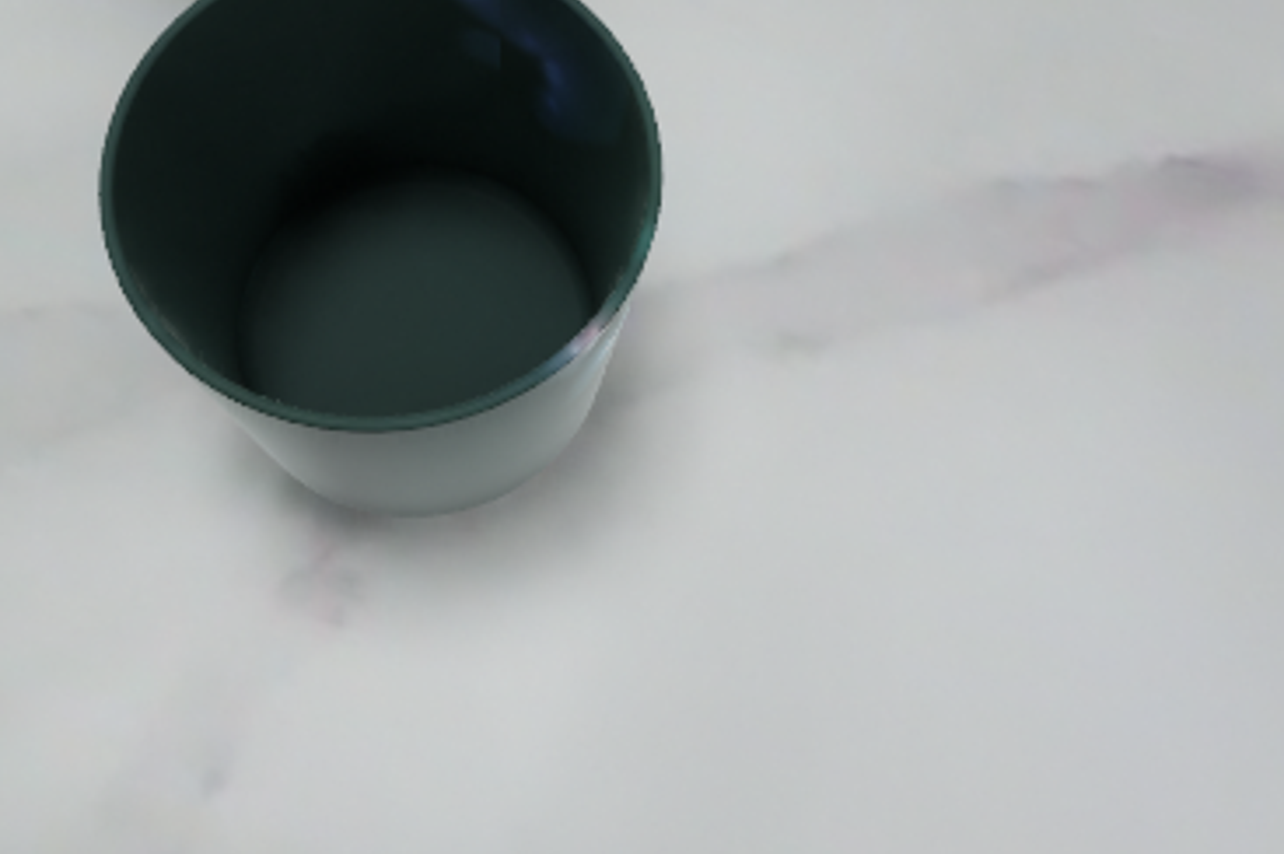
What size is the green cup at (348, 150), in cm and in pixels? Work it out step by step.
Real size ~ 10.1 cm
Opposite edges: (198, 0), (594, 396)
Size in pixels = sqrt((594 - 198)**2 + (396 - 0)**2) = 560 px
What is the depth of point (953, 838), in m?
0.244
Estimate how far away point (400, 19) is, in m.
0.240
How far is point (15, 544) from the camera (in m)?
0.262
